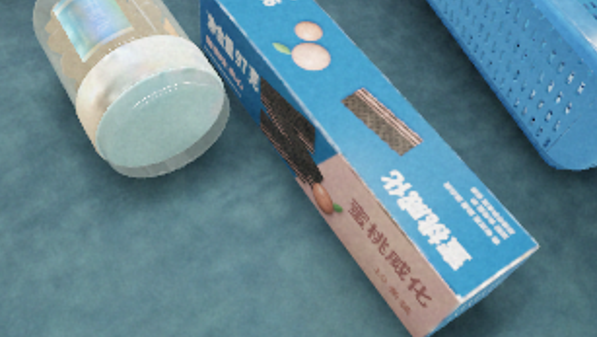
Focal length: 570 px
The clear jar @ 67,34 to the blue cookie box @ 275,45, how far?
10 cm

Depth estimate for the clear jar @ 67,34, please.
26 cm

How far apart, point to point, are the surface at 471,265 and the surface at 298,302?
8 cm

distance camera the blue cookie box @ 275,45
29 cm

